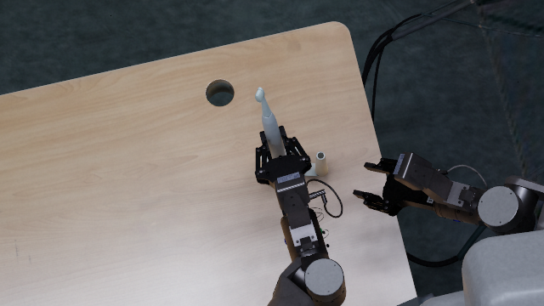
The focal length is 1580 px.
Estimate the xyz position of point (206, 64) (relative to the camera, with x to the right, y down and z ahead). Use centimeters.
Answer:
(-11.5, -15.5, 277.0)

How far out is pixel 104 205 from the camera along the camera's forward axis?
106.52 inches

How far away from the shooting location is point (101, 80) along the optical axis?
2.77m

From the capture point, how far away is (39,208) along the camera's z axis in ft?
8.88

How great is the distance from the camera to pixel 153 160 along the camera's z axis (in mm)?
2725

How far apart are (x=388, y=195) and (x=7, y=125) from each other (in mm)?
692

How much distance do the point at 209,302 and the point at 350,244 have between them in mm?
257

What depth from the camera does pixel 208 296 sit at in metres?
2.65

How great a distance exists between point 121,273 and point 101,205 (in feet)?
0.41

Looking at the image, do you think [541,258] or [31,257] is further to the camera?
[31,257]

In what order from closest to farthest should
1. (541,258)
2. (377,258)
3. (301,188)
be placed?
(541,258)
(301,188)
(377,258)

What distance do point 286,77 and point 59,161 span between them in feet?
1.37

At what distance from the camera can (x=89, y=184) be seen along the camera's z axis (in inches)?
106.95

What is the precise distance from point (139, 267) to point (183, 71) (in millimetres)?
355

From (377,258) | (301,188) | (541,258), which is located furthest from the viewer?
(377,258)

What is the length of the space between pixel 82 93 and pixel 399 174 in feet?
2.16

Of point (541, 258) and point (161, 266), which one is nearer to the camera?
point (541, 258)

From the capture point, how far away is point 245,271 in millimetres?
2665

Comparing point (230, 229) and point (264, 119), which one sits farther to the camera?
point (230, 229)

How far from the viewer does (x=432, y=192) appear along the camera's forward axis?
2420 millimetres

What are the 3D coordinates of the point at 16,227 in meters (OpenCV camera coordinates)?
(-0.436, 0.127, 2.700)

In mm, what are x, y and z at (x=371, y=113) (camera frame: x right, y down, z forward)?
(211, -84, 3348)

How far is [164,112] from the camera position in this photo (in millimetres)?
2748
